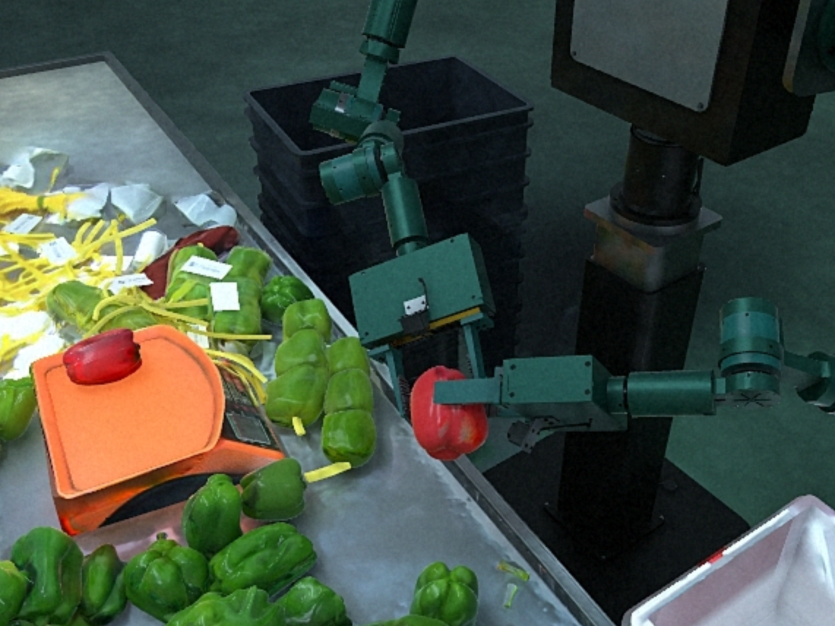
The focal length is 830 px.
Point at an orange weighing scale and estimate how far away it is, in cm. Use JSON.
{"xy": [142, 413], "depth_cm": 110.7}
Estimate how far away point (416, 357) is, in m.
2.167
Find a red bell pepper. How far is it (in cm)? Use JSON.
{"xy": [459, 424], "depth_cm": 84.2}
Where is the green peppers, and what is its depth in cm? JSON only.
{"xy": [341, 435], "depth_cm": 113.2}
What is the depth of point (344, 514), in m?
1.104
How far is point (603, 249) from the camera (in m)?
1.256
